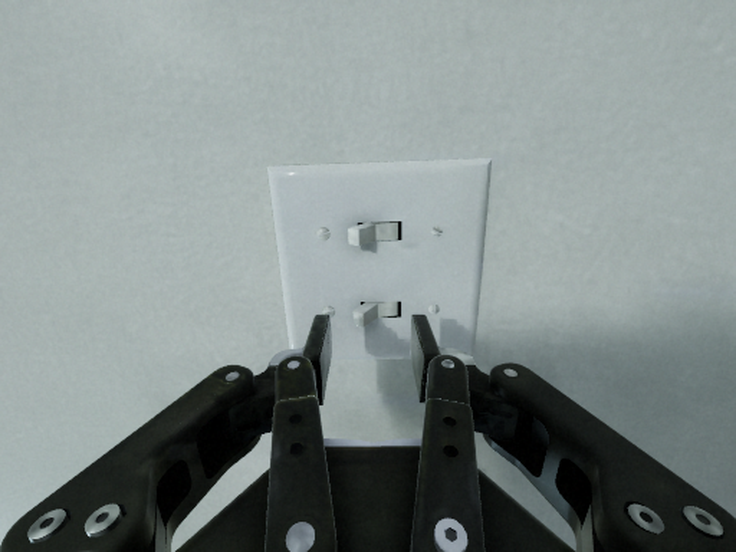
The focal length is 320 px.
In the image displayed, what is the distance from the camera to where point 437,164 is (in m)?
0.160

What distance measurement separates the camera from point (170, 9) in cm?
14.4

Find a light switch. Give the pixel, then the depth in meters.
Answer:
(358, 232), 0.157 meters

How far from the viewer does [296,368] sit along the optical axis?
10.5cm

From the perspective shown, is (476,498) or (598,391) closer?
(476,498)

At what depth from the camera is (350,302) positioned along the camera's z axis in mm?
184

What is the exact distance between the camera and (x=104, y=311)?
19.3 cm

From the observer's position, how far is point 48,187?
0.170 meters

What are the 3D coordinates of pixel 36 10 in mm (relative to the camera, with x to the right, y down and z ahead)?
(-149, -119, 145)

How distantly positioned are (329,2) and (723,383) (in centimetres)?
31.3

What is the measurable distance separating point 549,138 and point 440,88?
6.0cm

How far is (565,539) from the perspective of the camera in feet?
0.828

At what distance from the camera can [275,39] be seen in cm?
14.7

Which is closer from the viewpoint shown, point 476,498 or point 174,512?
point 476,498

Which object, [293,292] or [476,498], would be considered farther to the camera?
[293,292]

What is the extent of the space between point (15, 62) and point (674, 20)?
0.993 ft

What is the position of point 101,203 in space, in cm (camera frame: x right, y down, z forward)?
(-14.3, -3.9, 17.2)
